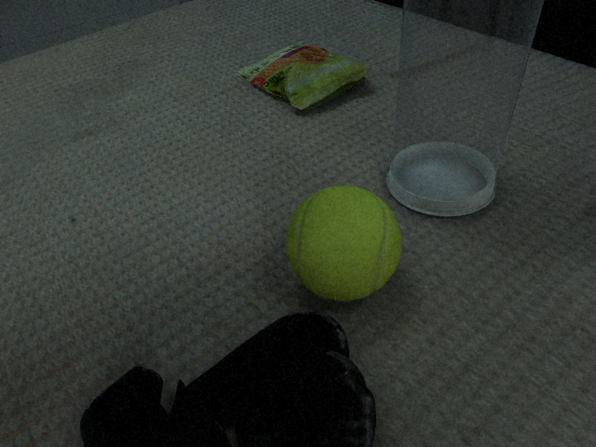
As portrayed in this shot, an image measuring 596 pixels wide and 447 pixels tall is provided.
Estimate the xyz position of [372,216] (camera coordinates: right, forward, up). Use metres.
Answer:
(0.039, 0.277, 0.004)

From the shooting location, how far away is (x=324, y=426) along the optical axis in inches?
8.55

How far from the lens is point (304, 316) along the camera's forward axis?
27.3 cm

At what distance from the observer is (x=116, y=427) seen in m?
0.235

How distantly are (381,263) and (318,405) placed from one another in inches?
3.42

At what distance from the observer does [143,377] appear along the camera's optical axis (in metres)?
0.254

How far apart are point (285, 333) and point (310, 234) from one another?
5.3 centimetres

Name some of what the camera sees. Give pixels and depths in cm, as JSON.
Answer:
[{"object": "clear plastic cylinder", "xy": [447, 108], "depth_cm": 30.8}, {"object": "green snack bag", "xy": [320, 70], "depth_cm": 48.9}]

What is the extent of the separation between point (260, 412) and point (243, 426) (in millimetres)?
15

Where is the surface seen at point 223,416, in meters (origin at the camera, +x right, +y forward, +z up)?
(-0.036, 0.259, -0.094)

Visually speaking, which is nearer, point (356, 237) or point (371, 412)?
point (371, 412)

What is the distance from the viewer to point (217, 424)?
0.242 m

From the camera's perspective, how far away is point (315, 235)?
0.276 m

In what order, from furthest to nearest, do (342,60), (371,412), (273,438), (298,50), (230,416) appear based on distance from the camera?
(298,50)
(342,60)
(230,416)
(371,412)
(273,438)

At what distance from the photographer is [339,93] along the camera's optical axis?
0.490m

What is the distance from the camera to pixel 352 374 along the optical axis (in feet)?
0.768

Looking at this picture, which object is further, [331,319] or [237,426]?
[331,319]
